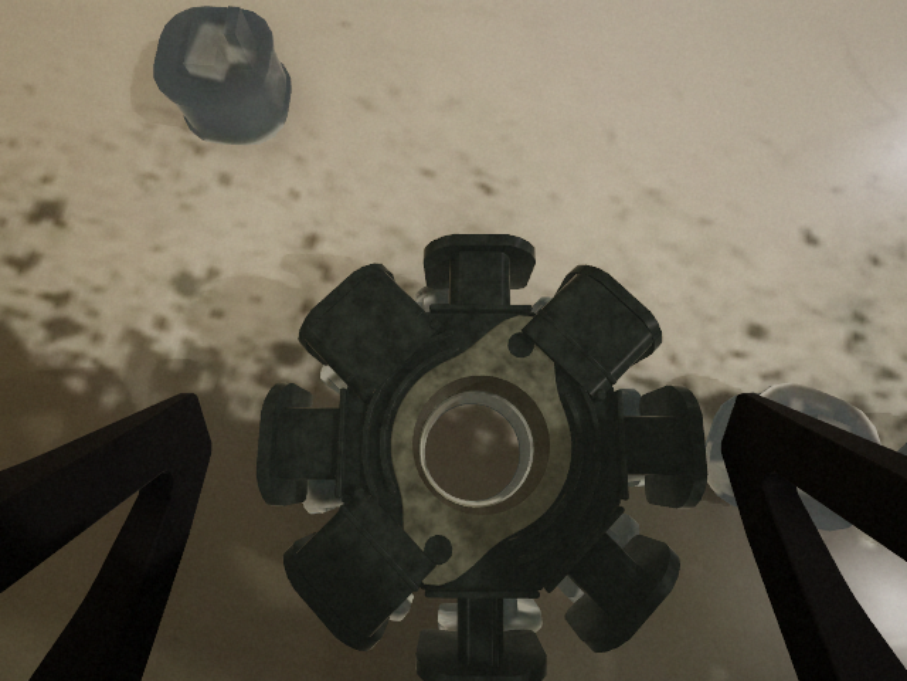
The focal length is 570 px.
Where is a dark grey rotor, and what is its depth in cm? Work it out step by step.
Pixel: (370, 338)
Opposite edges: (327, 520), (684, 385)
Size in the image = √((684 - 327)² + (520 - 385)²) = 382 px
Physical size ≈ 6.9 cm
Distance = focal length · physical size / size in the image = 570 · 6.9 / 382 = 10.3 cm
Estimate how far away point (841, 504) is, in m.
0.078
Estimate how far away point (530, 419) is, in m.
0.118
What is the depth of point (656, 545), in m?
0.103
